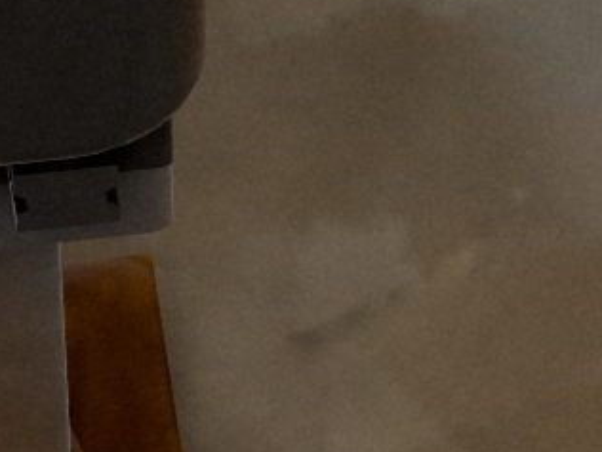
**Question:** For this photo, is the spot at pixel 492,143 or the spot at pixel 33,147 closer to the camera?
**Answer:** spot at pixel 33,147

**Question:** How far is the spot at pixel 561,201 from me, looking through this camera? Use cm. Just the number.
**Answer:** 37.4

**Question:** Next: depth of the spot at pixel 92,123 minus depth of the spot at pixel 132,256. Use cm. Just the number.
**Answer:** -14.2

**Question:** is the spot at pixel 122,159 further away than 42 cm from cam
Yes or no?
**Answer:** No

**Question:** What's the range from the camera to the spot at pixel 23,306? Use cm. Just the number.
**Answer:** 26.3

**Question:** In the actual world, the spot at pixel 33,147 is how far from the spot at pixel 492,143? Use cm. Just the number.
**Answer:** 17.0

